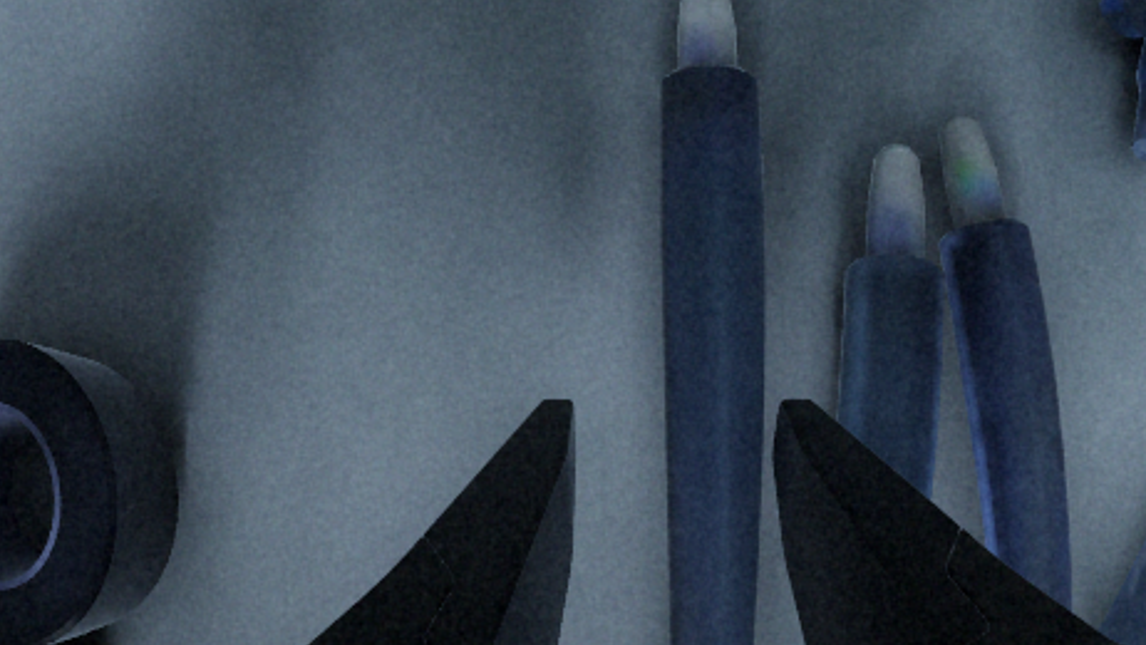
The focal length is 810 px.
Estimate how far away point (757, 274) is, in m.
0.12
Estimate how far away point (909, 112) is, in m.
0.14
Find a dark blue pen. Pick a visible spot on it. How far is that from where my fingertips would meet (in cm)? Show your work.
Where the fingertips would meet: pixel (675, 431), depth ≈ 11.0 cm
Dark blue pen: pixel (713, 430), depth ≈ 11.6 cm
Forward = object depth - fingertip depth = 11.6 - 11.0 = 0.6 cm
Right of the fingertips ≈ 0.6 cm
Down from the fingertips ≈ 0.1 cm
Total distance = √(forward² + right² + down²) = √(0.6² + 0.6² + 0.1²) = 0.9 cm
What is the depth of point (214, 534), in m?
0.12
